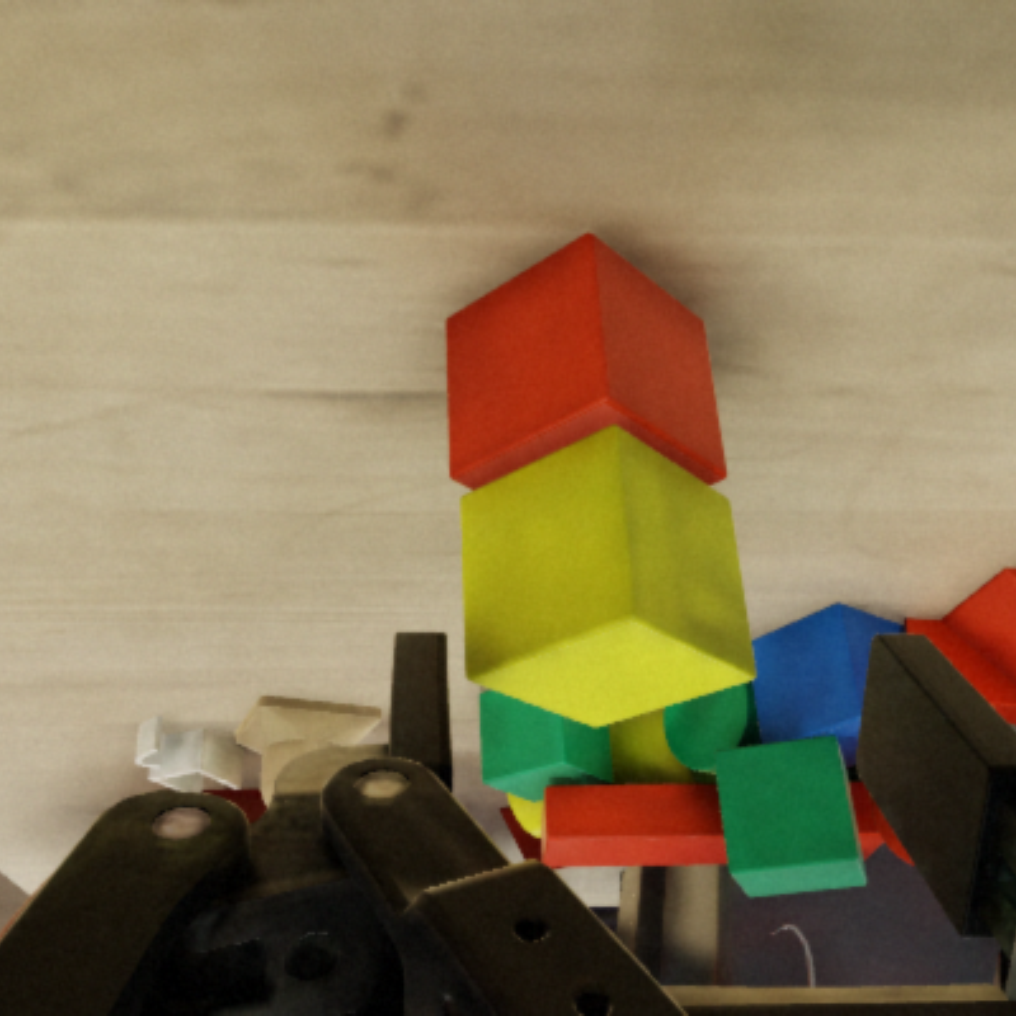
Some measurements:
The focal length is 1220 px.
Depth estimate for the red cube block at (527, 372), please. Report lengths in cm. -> Approximately 17 cm
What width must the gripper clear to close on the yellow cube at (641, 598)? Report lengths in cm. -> Approximately 4 cm
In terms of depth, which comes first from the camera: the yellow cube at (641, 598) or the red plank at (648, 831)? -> The yellow cube
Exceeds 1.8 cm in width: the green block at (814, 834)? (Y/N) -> Y
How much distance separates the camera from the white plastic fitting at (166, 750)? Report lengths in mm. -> Approximately 357 mm
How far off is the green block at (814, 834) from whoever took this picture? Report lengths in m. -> Approximately 0.28 m
